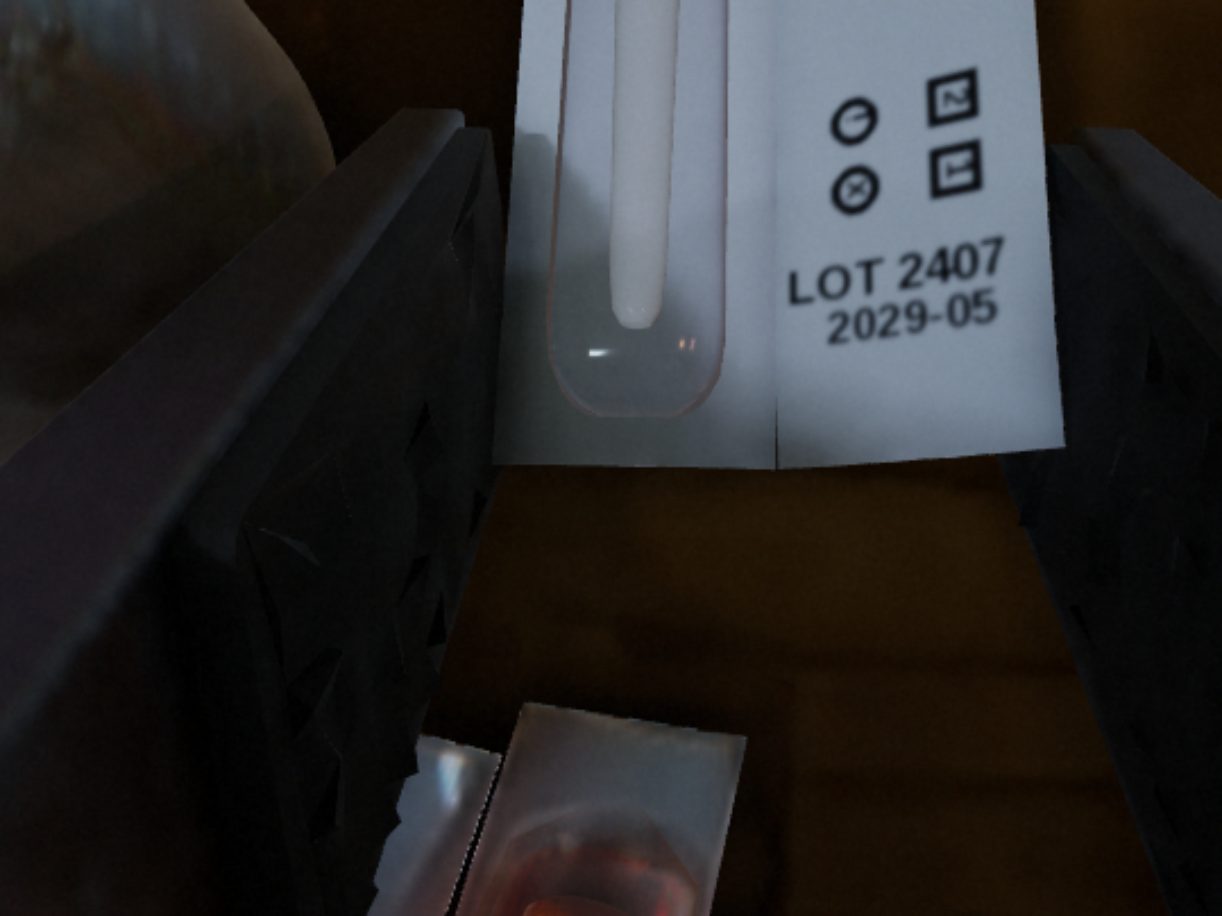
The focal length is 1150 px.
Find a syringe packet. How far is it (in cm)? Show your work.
Pixel: (606, 842)
Opposite edges: (478, 840), (713, 891)
Apparent size = √((713 - 478)² + (891 - 840)²) = 240 px
Physical size ≈ 1.9 cm
Depth = focal length · physical size / apparent size = 1150 · 1.9 / 240 = 9.1 cm
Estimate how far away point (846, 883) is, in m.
0.10
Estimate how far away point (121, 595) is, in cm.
3.3
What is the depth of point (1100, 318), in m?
0.06
